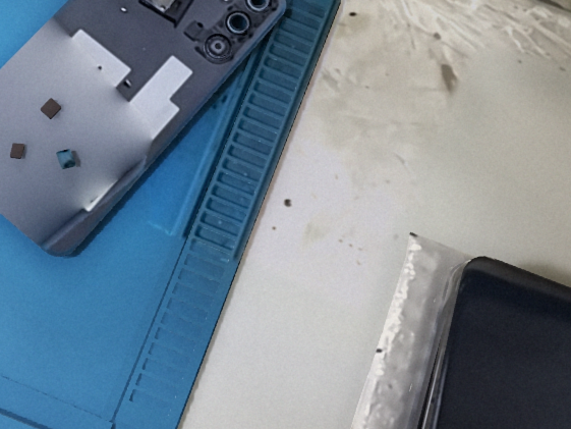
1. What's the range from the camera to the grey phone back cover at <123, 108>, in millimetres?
Approximately 323 millimetres.
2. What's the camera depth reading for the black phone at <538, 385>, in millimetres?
Approximately 310 millimetres.
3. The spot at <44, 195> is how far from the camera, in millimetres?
Approximately 308 millimetres.
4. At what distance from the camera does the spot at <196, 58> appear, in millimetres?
Approximately 335 millimetres.
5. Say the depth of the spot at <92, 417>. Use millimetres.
Approximately 295 millimetres.
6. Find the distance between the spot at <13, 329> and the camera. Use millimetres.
Approximately 298 millimetres.
